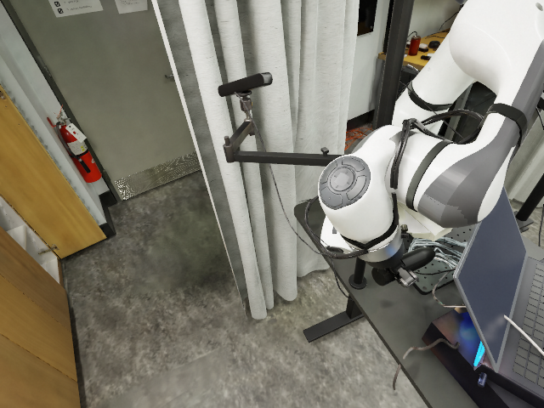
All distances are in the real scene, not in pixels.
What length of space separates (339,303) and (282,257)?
1.811ft

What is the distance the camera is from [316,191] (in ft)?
5.152

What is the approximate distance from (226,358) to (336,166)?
1611mm

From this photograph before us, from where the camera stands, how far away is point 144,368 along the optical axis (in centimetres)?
165.3

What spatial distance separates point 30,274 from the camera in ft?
5.131

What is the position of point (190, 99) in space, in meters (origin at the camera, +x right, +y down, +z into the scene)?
(-0.284, -0.367, 1.042)

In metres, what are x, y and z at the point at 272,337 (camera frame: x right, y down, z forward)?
(0.002, 0.774, 1.733)

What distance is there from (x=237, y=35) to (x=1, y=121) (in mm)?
1468

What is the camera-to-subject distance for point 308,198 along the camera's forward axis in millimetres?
1561

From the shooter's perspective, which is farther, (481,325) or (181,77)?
(181,77)

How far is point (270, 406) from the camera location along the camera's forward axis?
58.41 inches

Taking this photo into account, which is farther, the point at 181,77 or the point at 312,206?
the point at 312,206

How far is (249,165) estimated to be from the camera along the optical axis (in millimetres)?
1143

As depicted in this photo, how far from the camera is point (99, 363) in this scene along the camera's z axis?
5.541 ft

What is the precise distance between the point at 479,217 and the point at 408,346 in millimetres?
525

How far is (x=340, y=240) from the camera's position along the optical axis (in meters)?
0.485

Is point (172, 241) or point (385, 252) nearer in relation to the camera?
point (385, 252)

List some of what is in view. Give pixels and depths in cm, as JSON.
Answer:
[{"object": "brown wooden panel", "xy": [56, 349], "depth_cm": 146.6}, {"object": "open pantry door", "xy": [14, 128], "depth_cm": 158.9}]
